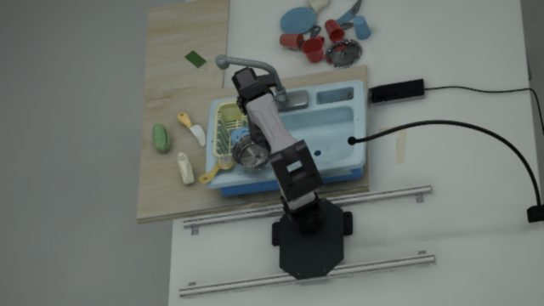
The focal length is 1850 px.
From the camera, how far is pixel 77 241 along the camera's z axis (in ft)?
18.47

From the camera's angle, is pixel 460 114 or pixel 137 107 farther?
pixel 137 107

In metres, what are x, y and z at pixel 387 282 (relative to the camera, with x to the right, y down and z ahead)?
(0.269, 0.302, 4.323)

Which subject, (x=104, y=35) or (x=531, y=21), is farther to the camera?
(x=104, y=35)

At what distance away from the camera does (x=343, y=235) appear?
14.569 ft

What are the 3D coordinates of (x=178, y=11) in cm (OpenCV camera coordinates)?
(-25.4, -38.7, 506.2)

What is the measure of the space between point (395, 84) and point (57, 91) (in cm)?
170.9

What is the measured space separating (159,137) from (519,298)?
106.4 centimetres

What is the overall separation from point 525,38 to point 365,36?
1.02m

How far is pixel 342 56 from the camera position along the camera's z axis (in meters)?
4.81

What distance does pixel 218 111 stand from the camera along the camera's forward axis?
183.71 inches

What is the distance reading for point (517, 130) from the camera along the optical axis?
177.80 inches

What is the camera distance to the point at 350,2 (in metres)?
4.94

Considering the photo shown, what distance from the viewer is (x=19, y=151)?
5.93 metres

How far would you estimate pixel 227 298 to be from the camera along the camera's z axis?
14.464 feet

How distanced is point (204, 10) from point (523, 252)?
1.24m

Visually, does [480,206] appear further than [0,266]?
No
